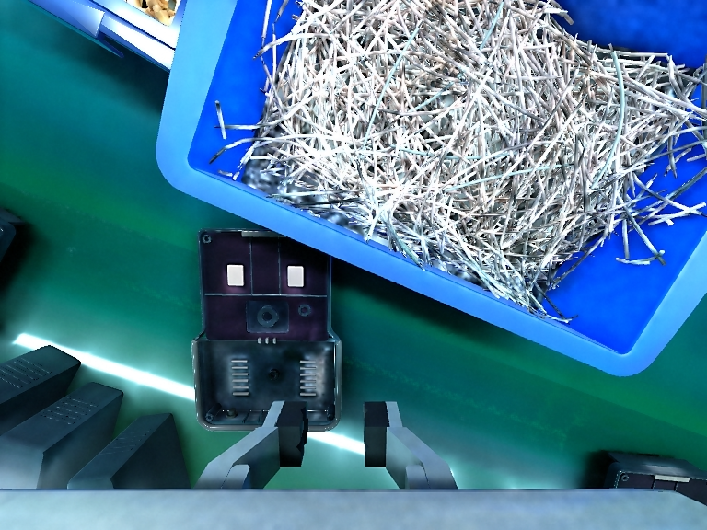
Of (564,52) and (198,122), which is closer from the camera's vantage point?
(198,122)

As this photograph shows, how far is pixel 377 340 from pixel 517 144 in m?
0.152

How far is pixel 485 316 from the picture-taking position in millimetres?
122

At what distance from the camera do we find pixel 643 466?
7.89 inches

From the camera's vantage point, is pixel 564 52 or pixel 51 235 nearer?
pixel 564 52

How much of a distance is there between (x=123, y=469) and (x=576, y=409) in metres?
0.325

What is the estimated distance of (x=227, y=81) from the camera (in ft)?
0.372

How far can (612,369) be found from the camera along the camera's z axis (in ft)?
0.418

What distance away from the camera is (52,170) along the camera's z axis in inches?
6.88

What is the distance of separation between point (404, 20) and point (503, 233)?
12.4 centimetres

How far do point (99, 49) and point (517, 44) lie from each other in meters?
0.245

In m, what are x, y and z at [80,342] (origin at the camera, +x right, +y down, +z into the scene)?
(-0.205, 0.058, 0.195)

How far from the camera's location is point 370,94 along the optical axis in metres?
0.135

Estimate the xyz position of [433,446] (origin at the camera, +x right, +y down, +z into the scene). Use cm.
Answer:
(6.6, 15.0, 21.4)

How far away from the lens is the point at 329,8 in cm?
12.8

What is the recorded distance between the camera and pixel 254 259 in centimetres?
16.7

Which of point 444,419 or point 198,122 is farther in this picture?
point 444,419
